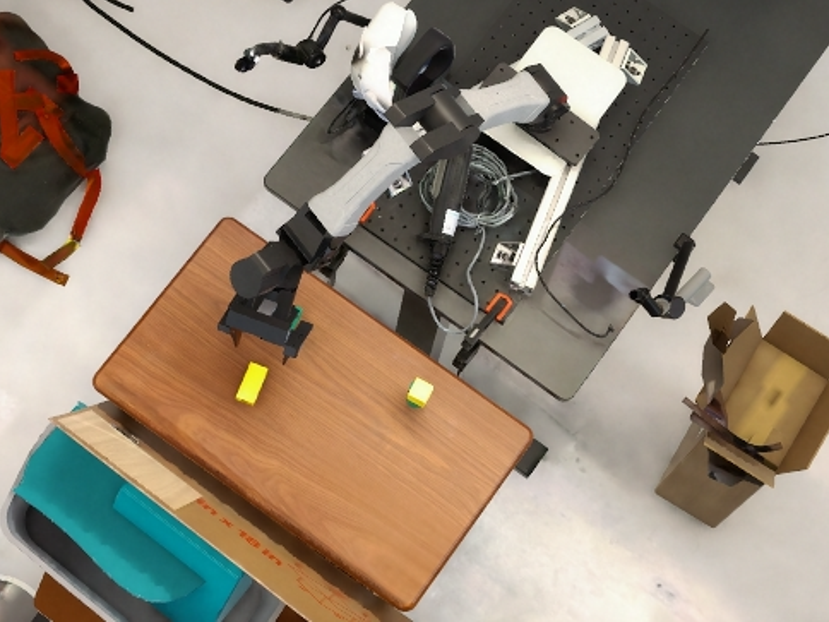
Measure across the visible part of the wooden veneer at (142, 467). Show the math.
Physical size ≈ 21.8 cm
Opposite edges: (73, 414), (189, 503)
Size in pixels = sqrt((189 - 73)^2 + (503 - 414)^2) = 146 px
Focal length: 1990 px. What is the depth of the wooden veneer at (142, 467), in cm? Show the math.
Depth = focal length * physical size / size in pixels = 1990 * 21.8 / 146 = 297.1 cm
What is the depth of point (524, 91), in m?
2.969
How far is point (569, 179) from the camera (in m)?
3.152
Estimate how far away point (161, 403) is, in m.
3.035
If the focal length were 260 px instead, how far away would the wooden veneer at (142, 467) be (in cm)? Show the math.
Depth = focal length * physical size / size in pixels = 260 * 21.8 / 146 = 38.8 cm
